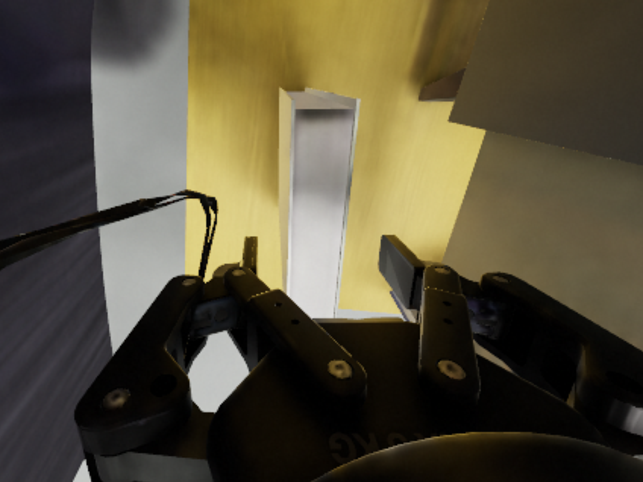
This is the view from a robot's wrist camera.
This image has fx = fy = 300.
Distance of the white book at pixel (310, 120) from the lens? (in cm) ~14.9 cm
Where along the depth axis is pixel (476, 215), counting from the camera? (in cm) ~30.5 cm
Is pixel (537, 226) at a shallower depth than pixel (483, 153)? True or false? true
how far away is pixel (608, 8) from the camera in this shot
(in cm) ~17.7 cm
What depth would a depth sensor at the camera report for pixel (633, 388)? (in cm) ~9.1 cm
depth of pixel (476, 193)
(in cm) ~30.4 cm
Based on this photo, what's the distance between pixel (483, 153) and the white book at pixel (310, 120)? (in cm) ~20.6 cm
